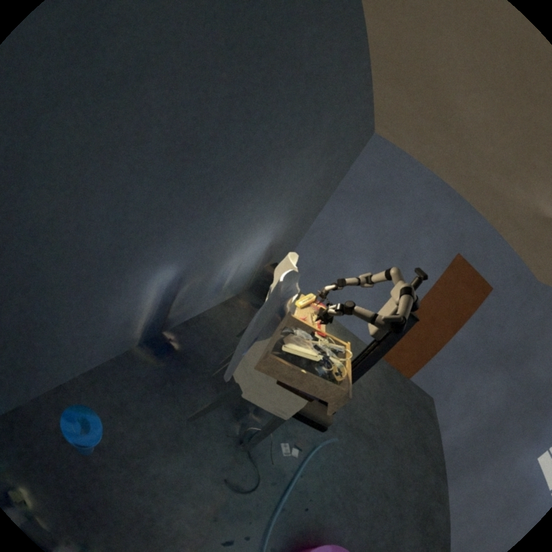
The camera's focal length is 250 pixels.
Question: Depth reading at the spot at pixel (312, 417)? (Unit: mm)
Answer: 1708 mm

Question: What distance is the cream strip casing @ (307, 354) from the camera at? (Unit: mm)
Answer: 1099 mm

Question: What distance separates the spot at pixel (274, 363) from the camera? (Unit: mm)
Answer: 1049 mm

